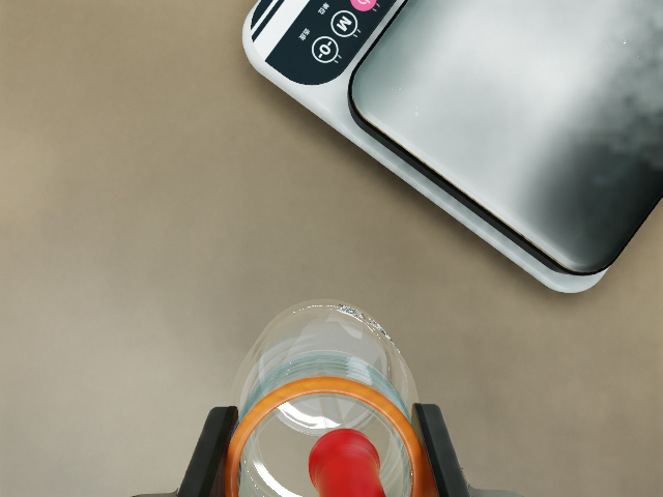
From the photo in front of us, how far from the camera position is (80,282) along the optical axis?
26.8cm

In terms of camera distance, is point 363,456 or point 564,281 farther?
point 564,281

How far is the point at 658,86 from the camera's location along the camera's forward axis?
0.779ft

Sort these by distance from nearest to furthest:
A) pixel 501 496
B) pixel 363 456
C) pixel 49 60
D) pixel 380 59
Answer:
pixel 501 496 < pixel 363 456 < pixel 380 59 < pixel 49 60

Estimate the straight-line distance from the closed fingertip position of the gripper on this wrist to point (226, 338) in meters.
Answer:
0.14

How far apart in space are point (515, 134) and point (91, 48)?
20.3cm

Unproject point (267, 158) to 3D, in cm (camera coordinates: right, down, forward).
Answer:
(-3.1, -4.4, 26.8)

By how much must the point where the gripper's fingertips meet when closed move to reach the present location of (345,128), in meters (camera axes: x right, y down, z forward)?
(0.008, -0.101, 0.116)

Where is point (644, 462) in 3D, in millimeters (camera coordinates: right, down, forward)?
(153, 105, 270)

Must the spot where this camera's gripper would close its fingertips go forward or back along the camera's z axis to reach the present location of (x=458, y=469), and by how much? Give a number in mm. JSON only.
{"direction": "back", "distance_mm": 30}

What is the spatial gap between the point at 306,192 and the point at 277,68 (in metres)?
0.06

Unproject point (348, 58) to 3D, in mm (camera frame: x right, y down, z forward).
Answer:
(8, -84, 245)

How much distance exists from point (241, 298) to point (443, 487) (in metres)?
0.18

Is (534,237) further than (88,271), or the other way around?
(88,271)

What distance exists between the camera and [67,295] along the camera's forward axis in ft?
0.88

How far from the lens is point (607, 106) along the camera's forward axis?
0.778 feet

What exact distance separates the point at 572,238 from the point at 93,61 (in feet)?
0.78

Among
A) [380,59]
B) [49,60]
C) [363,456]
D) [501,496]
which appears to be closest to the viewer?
[501,496]

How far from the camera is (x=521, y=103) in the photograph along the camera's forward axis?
9.32 inches

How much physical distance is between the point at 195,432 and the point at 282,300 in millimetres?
77

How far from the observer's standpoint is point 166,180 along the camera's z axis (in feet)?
0.88

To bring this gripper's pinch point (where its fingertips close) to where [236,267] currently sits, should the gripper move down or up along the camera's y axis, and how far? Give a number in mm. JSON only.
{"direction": "up", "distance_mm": 37}

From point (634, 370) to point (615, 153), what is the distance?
108mm

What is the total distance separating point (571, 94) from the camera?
237mm

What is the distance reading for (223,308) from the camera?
0.27 m

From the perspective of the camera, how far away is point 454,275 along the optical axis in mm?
269
